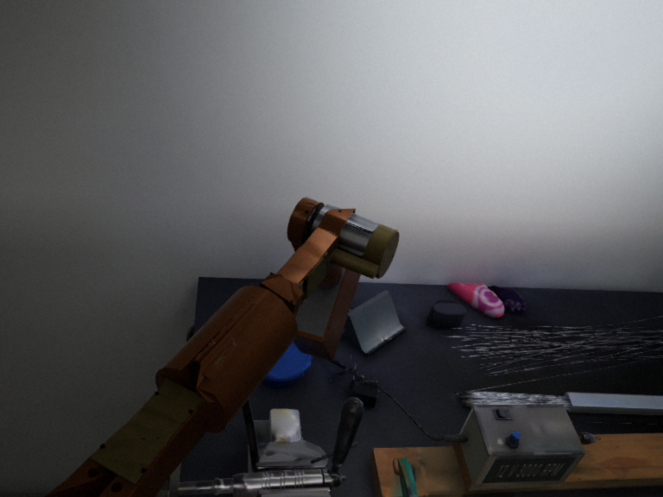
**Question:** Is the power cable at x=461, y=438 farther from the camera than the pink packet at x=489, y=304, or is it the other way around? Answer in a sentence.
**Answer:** Between the pink packet at x=489, y=304 and the power cable at x=461, y=438, the one that lies farther from the camera is the pink packet.

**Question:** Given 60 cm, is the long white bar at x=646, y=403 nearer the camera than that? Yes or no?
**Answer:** No.

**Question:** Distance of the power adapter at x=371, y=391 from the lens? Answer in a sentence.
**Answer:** Seen from the camera, the power adapter at x=371, y=391 lies at a depth of 79.9 cm.

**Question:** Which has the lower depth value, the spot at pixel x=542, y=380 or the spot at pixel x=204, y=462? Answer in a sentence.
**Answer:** Of the spot at pixel x=542, y=380 and the spot at pixel x=204, y=462, the one in front from the camera's view is the spot at pixel x=204, y=462.

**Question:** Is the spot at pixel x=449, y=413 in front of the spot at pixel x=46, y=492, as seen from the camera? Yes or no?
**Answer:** Yes.

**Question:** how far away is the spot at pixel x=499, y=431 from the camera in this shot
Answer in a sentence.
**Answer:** The estimated depth of the spot at pixel x=499, y=431 from the camera is 66.9 cm.

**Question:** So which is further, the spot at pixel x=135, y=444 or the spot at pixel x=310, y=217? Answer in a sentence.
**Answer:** In this photo, of the spot at pixel x=135, y=444 and the spot at pixel x=310, y=217, the more distant one is the spot at pixel x=310, y=217.

